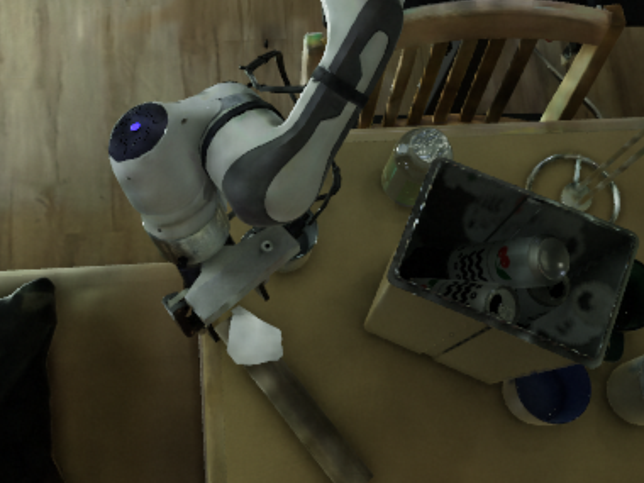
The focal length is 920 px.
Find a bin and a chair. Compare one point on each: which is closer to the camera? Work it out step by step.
Bin: pixel (429, 316), depth: about 103.0 cm
Chair: pixel (434, 26), depth: about 133.2 cm
Compare the depths: 103.0 < 133.2
Closer: bin
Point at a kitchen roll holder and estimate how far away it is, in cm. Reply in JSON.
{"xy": [580, 195], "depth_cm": 132.4}
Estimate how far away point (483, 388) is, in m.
1.248
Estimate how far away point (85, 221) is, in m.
2.133
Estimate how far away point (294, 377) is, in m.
1.216
